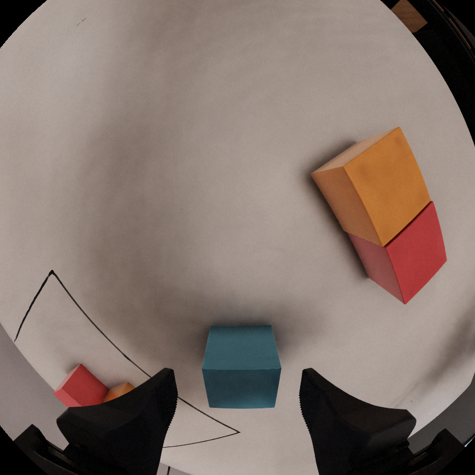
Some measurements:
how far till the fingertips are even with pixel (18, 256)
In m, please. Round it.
Still 0.02 m.
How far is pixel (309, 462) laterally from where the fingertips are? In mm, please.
About 119 mm to the right, I think.
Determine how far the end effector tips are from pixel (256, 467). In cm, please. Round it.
approx 31 cm
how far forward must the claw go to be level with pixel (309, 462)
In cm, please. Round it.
Something like 10 cm.
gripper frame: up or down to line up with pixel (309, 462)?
Go down.
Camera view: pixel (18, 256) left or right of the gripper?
Easy: left.
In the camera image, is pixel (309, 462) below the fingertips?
Yes.
